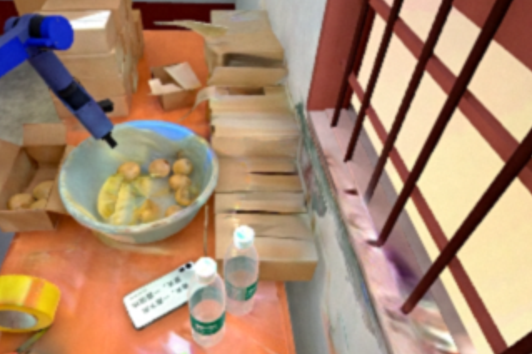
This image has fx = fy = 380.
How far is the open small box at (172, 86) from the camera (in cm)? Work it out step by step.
Actual size ≈ 14.9 cm
Opposite edges: (152, 90), (199, 82)
Apparent size = √((199 - 152)² + (90 - 82)²) = 48 px
Distance from the camera = focal length · actual size / apparent size = 380 · 14.9 / 48 = 118.0 cm
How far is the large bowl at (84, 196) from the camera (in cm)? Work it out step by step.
Actual size ≈ 33.3 cm
Opposite edges: (58, 182), (216, 182)
Apparent size = 216 - 58 = 158 px
Distance from the camera = focal length · actual size / apparent size = 380 · 33.3 / 158 = 80.1 cm
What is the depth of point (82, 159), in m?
0.876
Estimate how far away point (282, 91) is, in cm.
102.8
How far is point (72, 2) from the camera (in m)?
1.061
